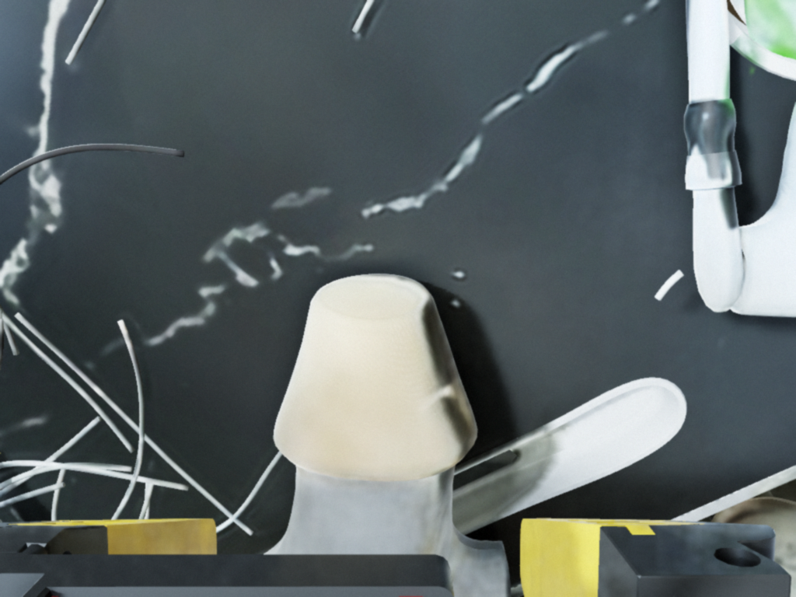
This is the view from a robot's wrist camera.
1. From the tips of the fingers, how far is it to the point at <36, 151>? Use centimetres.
I'd put it at 12.3 centimetres.
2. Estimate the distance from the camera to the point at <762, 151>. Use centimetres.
The depth is 18.9 centimetres.
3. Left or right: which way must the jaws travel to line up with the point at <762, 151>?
Going by the photo, right.
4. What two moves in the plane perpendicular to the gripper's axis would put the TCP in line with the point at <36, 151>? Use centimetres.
The sideways and vertical offset from the gripper's axis to the point at <36, 151> is 8.1 centimetres to the left and 9.0 centimetres up.
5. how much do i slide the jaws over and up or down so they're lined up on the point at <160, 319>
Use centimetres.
5.6 centimetres to the left and 4.7 centimetres up, then it's aligned.
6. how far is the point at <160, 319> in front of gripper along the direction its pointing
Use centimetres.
It's 3.6 centimetres.
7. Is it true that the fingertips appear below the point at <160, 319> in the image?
Yes.
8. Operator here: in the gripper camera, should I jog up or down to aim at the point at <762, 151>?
Up, in its own frame.
